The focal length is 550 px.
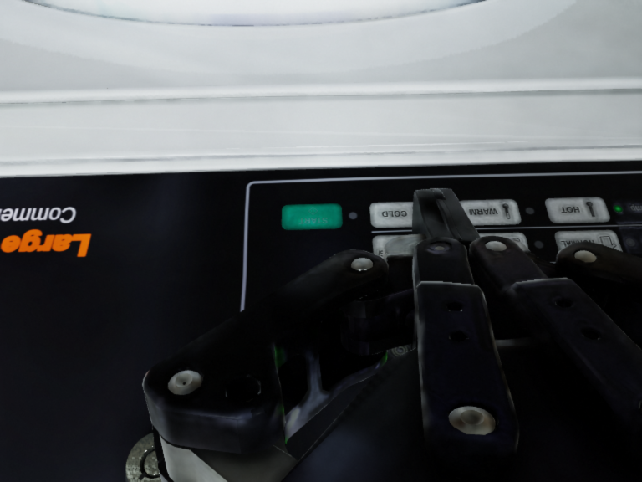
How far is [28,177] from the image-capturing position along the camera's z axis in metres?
0.227

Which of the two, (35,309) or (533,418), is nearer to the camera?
(533,418)

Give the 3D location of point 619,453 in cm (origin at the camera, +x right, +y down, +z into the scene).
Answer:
(4.1, 2.9, 7.5)

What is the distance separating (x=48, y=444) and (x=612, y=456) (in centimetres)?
16.0

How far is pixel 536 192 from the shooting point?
0.719ft

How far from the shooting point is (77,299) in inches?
7.77

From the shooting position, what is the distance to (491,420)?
7.3cm

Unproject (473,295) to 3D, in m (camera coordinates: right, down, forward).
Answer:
(0.028, 0.010, 0.101)

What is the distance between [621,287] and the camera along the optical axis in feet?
0.368

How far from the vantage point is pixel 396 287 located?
12.2 centimetres

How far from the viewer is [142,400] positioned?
0.178 m

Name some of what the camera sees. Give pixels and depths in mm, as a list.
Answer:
- hot button (590,209): 214 mm
- cold button (392,210): 215 mm
- start button (329,213): 215 mm
- warm button (509,214): 213 mm

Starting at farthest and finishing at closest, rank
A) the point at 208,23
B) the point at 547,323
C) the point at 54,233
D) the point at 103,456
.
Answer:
the point at 208,23, the point at 54,233, the point at 103,456, the point at 547,323

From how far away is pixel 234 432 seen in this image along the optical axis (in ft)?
0.272

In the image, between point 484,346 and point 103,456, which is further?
point 103,456

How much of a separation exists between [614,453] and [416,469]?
2.7 centimetres

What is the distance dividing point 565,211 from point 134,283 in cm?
16.5

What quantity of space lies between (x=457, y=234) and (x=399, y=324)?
29mm
